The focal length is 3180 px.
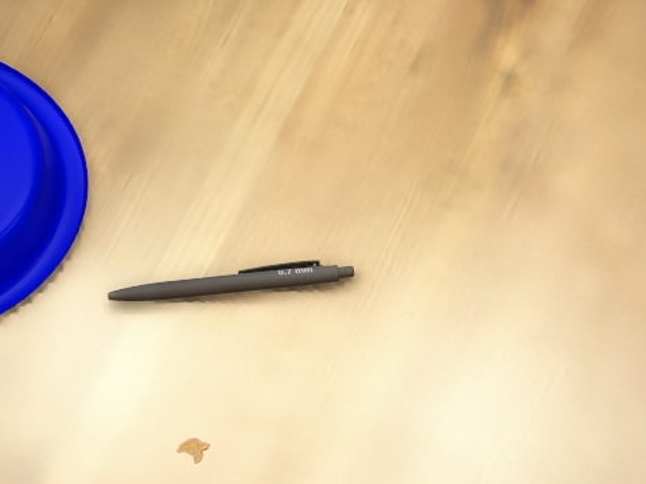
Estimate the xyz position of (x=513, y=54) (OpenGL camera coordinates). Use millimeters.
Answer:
(113, 111, -1886)

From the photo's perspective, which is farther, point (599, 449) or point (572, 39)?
point (572, 39)

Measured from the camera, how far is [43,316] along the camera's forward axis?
69.01 inches

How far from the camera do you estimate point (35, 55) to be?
1.872 meters

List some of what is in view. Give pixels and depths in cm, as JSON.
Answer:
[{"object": "grey pen", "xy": [158, 289], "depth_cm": 175.5}]

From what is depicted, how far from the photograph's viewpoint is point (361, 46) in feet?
6.186

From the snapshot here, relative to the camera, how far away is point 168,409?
5.633ft

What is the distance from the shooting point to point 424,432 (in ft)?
5.621

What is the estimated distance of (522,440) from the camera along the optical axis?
1712mm

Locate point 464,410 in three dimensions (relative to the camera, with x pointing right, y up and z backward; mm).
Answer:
(77, -92, -1723)

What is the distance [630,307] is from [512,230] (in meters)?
0.083

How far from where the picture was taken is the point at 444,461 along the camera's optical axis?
170.2 cm

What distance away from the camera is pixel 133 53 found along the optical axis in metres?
1.876

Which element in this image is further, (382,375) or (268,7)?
(268,7)

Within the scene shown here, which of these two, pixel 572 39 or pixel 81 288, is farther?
pixel 572 39

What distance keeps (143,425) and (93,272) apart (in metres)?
0.108

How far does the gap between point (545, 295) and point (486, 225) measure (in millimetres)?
58

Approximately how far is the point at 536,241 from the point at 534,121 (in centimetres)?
8.9
